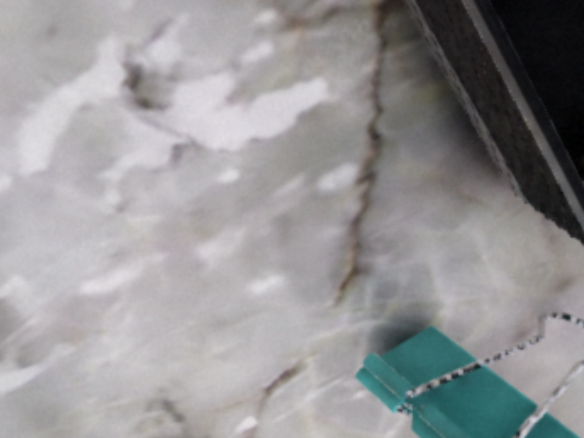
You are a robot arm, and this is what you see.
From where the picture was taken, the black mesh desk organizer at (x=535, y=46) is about fourteen centimetres away.
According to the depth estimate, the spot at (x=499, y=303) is seventeen centimetres from the camera.
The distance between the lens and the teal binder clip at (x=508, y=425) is fourteen centimetres.
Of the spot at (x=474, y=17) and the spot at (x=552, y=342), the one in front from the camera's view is the spot at (x=474, y=17).
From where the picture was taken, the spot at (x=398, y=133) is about fourteen centimetres away.
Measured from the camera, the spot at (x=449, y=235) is sixteen centimetres away.
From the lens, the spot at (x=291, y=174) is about fourteen centimetres away.
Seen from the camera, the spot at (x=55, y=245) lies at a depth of fourteen centimetres.
